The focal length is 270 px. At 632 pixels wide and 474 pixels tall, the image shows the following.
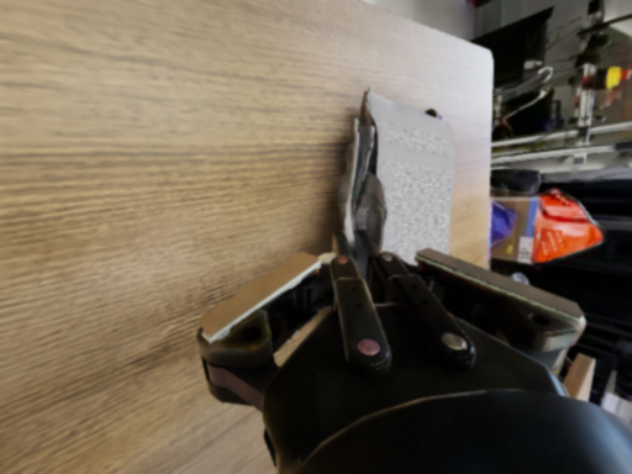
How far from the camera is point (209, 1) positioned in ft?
0.496

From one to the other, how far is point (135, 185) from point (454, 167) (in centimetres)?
33.4

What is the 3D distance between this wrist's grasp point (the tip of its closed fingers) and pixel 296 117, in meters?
0.098

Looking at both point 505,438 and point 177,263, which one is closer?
point 505,438

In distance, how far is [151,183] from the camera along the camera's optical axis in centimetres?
14.5

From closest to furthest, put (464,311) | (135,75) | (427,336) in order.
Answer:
1. (427,336)
2. (464,311)
3. (135,75)

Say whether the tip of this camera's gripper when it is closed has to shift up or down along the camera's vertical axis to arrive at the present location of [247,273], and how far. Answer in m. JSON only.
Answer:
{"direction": "down", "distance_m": 0.020}

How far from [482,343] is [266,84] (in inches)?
7.23

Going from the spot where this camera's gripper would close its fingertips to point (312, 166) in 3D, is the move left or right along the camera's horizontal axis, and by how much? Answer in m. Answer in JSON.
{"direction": "left", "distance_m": 0.023}

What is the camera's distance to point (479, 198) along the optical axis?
38.2cm

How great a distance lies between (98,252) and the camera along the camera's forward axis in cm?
13.5

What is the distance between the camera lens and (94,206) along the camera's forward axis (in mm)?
132

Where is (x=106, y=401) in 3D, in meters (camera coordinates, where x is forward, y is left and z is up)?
(0.144, 0.112, -0.089)

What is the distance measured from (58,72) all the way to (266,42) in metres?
0.111

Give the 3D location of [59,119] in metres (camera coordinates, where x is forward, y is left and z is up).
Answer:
(0.121, 0.116, 0.053)

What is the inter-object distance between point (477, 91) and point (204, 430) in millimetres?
453

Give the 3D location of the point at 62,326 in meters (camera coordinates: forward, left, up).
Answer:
(0.130, 0.123, -0.043)

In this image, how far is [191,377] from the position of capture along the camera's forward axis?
16.9cm

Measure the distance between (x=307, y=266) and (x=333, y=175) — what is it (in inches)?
4.78

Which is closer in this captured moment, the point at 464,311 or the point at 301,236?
the point at 464,311

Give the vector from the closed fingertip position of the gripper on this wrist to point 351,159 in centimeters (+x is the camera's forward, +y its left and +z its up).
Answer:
(2.3, -0.5, 6.2)

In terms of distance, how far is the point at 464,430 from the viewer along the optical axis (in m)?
0.037

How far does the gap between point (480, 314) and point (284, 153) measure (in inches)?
5.96

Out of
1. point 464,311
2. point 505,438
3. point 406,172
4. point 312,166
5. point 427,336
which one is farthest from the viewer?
point 406,172

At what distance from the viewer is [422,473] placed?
0.114 feet

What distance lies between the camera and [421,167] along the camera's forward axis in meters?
0.251

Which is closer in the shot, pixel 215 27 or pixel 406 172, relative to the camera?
pixel 215 27
